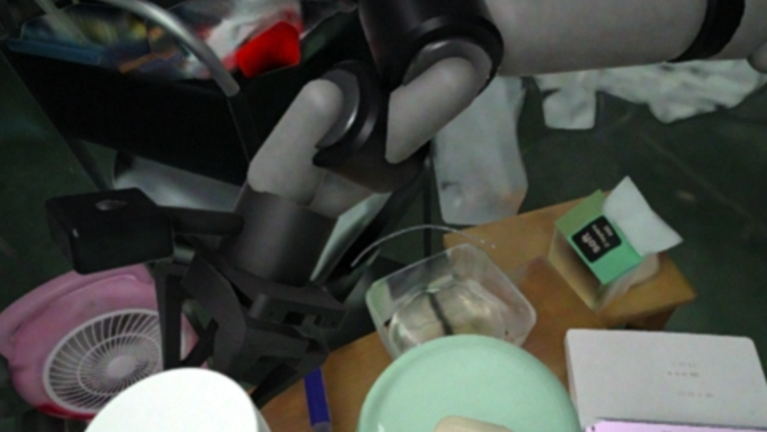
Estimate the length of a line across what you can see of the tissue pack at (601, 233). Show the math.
Real size: about 11.5 cm
Opposite edges: (577, 205), (635, 273)
Size in pixels = sqrt((635 - 577)^2 + (273 - 205)^2) = 89 px
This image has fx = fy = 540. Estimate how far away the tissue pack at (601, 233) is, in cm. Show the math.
Depth = focal length * real size / size in pixels = 540 * 11.5 / 89 = 69.8 cm
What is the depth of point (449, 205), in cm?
84.0
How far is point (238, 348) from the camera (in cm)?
27.4
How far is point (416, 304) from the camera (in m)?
0.434
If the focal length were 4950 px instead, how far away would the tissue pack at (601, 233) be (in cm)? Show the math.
Depth = focal length * real size / size in pixels = 4950 * 11.5 / 89 = 639.6 cm
